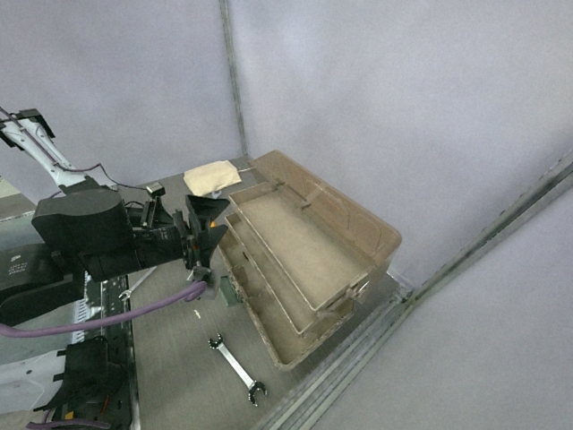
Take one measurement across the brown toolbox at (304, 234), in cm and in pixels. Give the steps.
Real size ≈ 34.9 cm
Edge pixels: (250, 316), (335, 189)
Size in pixels = sqrt((335 - 250)^2 + (316 - 189)^2) = 153 px
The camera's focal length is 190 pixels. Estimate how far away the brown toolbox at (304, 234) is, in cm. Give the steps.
Depth = focal length * real size / size in pixels = 190 * 34.9 / 153 = 43.3 cm
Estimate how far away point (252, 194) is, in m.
0.576
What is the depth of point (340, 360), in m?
0.467
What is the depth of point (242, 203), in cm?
57.2
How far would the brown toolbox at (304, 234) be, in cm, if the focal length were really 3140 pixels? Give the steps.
Depth = focal length * real size / size in pixels = 3140 * 34.9 / 153 = 716.2 cm
